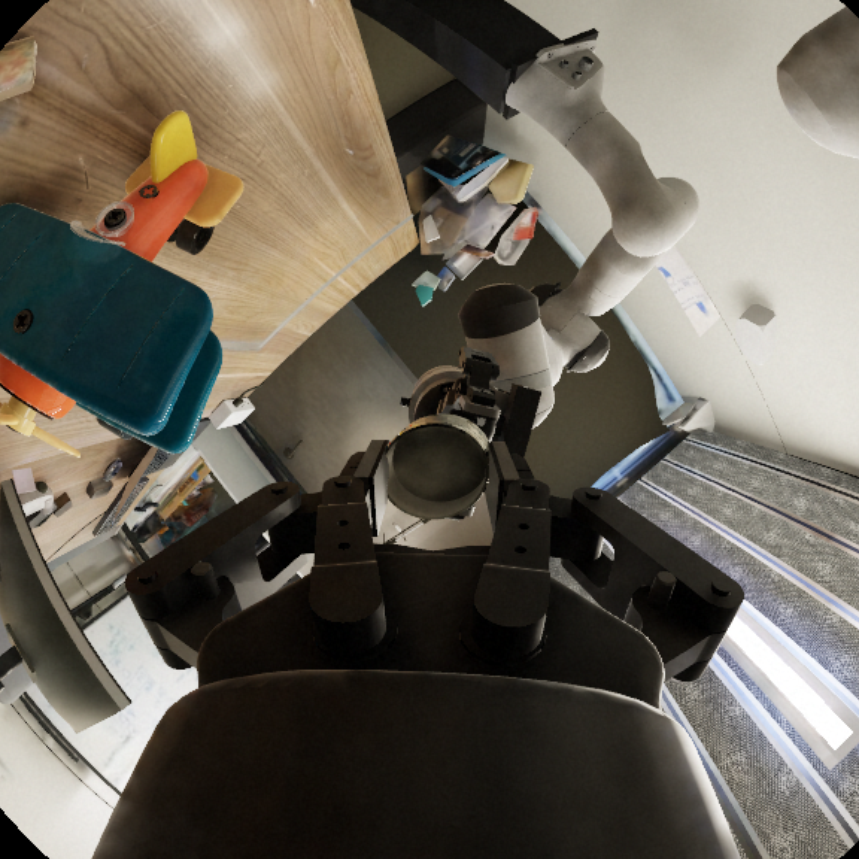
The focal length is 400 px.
(1) Find the left/right offset of the toy airplane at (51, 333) relative to the tips of the gripper.
a. left by 22.7 centimeters b. right by 22.7 centimeters
Solution: a. left by 22.7 centimeters
(2) In image space from the wrist cam, does the gripper go up or down toward the toy airplane?
a. down b. up
Solution: b. up
(3) In the approach direction, what's the distance between the fingertips and the toy airplane?
Solution: 1.7 centimeters
